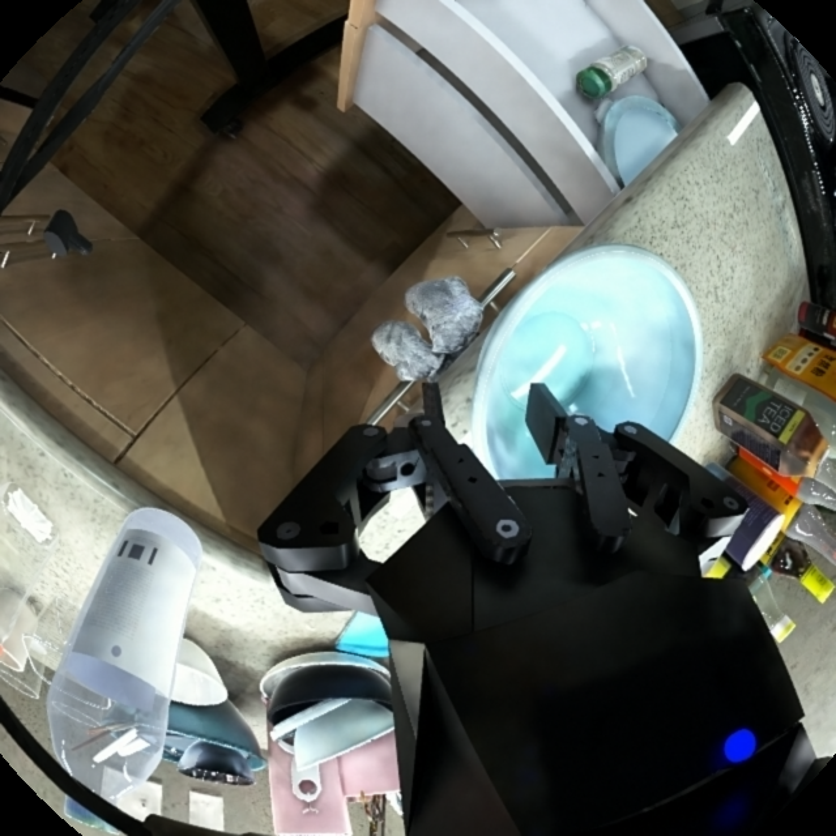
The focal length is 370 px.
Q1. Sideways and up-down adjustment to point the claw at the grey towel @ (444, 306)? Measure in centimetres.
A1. 0.4 to the left; 1.0 up

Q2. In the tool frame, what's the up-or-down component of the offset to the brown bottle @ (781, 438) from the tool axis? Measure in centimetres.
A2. 6.2 down

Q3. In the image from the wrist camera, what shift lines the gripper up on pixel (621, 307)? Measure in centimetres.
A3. 12.1 to the right; 3.4 up

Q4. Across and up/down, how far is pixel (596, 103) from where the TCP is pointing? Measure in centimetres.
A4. 18.3 to the right; 26.7 up

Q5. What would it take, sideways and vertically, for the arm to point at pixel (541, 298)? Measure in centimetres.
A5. 5.6 to the right; 3.5 up

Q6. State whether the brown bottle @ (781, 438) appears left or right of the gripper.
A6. right

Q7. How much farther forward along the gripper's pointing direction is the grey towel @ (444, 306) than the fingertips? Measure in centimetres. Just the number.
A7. 18.3

